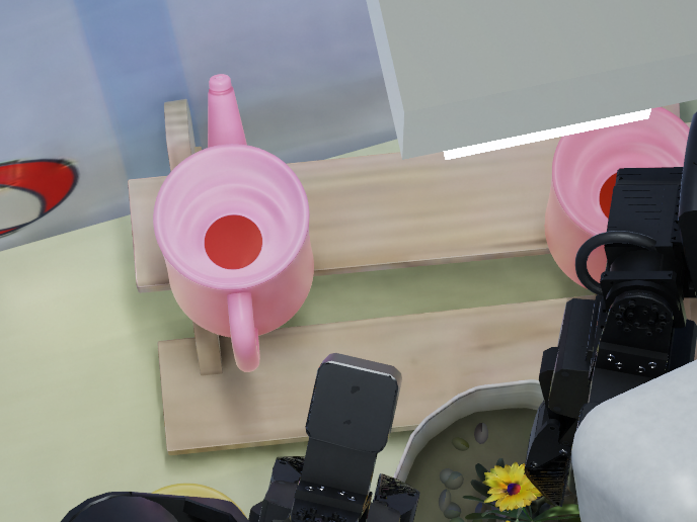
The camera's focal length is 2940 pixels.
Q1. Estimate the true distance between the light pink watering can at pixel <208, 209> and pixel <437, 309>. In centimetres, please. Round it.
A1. The distance is about 29 cm.

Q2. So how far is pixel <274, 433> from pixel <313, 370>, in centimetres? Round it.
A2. 5 cm or so.

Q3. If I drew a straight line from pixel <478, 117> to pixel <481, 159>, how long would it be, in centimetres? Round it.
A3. roughly 125 cm

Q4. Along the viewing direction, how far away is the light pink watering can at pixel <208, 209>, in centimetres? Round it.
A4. It's about 186 cm away.

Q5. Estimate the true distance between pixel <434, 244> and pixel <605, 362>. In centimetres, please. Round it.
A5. Close to 35 cm.

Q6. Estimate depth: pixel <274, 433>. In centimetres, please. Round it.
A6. That's 203 cm.

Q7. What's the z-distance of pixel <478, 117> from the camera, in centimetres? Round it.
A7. About 74 cm from the camera.

